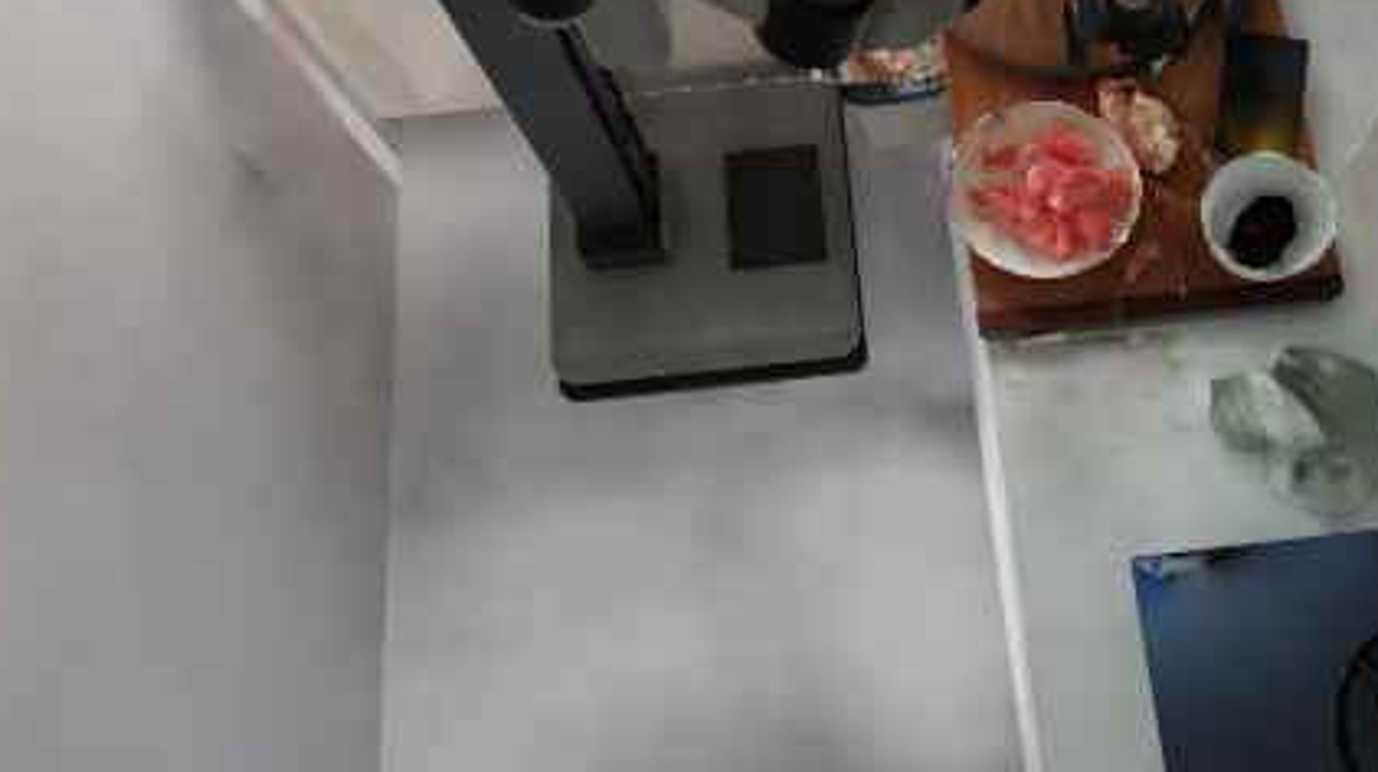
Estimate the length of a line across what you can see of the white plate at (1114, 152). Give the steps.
True span ~ 19.9 cm
Edges: (979, 254), (1109, 124)
Apparent span = sqrt((1109 - 979)**2 + (254 - 124)**2) = 184 px
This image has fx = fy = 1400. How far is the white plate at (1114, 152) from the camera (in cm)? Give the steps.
Depth = focal length * true span / apparent span = 1400 * 19.9 / 184 = 151.4 cm
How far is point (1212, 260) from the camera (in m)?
1.45
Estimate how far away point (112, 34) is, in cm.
156.6
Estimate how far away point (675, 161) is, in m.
2.23
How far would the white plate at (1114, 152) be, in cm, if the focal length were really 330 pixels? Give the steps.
Depth = focal length * true span / apparent span = 330 * 19.9 / 184 = 35.7 cm
